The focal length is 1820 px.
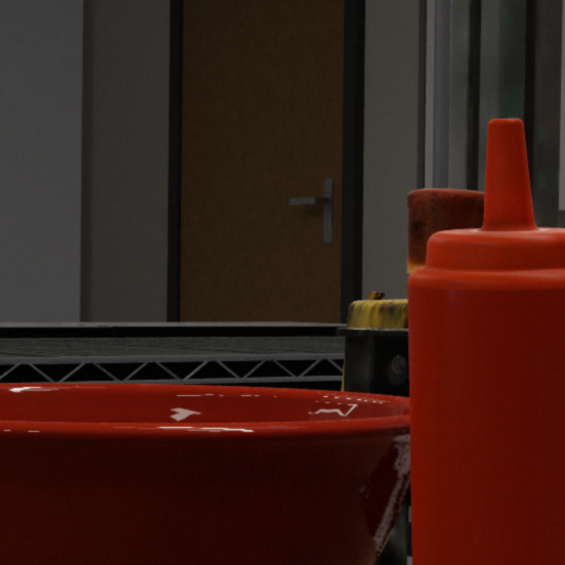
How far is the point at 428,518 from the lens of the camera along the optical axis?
302 millimetres

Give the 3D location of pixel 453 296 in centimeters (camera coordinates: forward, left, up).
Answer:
(29.6, -2.8, -0.2)

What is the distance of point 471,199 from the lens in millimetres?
735

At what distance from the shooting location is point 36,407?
50.1 centimetres

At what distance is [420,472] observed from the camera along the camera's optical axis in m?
0.304

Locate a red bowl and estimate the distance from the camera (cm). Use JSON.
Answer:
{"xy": [30, 478], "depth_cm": 36.5}

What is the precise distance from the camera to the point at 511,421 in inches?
11.54

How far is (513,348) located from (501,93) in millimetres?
556

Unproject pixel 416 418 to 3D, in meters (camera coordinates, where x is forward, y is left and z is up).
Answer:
(0.305, -0.023, -0.023)

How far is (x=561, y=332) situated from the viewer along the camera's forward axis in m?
0.294

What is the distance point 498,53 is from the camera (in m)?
0.837

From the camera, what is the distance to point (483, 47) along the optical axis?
846 mm
